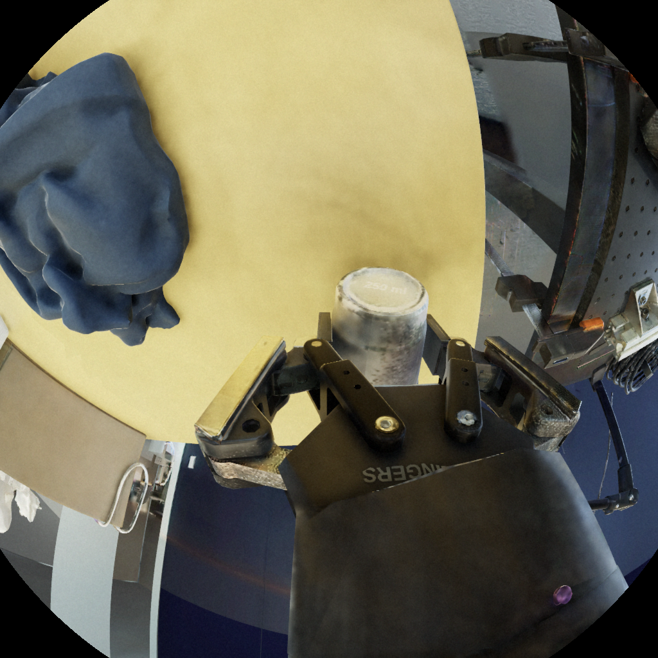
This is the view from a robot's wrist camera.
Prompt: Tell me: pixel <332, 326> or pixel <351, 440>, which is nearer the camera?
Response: Pixel <351, 440>.

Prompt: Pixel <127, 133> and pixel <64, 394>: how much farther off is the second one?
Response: 31.4 centimeters.

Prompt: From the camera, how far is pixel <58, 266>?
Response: 10.3 centimeters.

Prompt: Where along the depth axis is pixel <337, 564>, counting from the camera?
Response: 3.3 centimeters.

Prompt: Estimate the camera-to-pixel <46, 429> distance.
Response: 32.9 centimeters.

